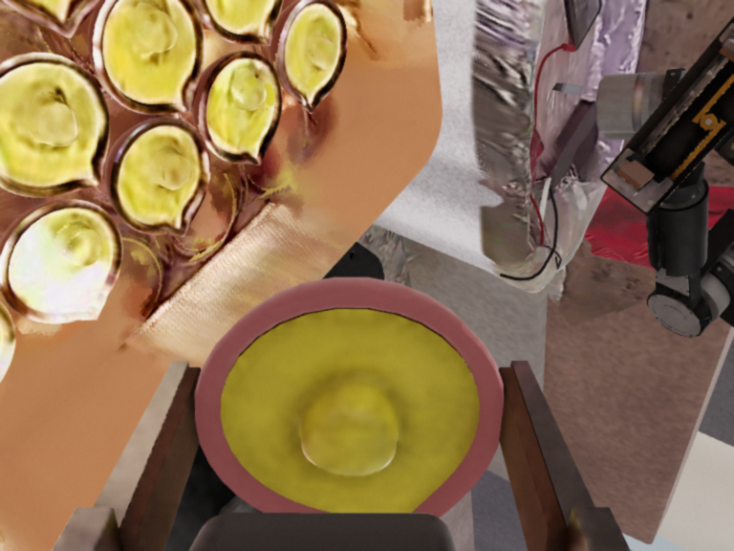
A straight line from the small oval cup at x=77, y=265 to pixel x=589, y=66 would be 81 centimeters long.
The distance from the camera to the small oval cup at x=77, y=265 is 36 centimeters.
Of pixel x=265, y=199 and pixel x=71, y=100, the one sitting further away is pixel x=265, y=199.
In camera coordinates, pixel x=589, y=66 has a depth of 94 centimeters.
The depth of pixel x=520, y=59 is 66 centimeters.
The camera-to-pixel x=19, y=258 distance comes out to 33 centimeters.
